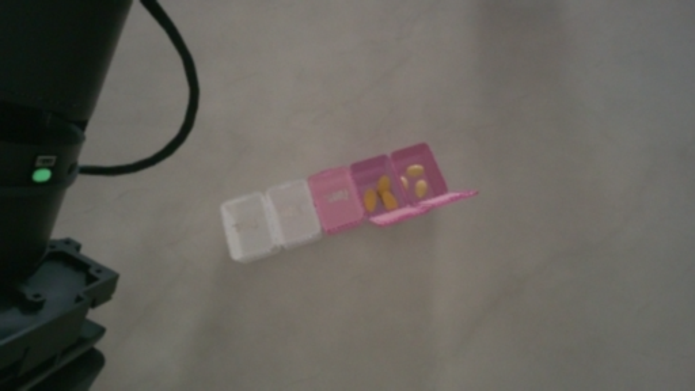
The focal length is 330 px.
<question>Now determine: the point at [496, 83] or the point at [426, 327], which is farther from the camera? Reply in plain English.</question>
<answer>The point at [496, 83] is more distant.</answer>
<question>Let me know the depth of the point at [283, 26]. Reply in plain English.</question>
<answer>That's 285 mm.</answer>
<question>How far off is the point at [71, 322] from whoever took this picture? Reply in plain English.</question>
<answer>It's roughly 106 mm from the lens.</answer>
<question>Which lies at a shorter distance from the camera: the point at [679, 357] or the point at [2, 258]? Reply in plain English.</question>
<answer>Should be the point at [2, 258].</answer>
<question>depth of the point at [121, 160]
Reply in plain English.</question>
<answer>245 mm or so.</answer>
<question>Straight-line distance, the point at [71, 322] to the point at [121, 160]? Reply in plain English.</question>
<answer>Approximately 172 mm.</answer>
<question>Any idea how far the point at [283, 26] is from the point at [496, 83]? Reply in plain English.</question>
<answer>About 184 mm apart.</answer>
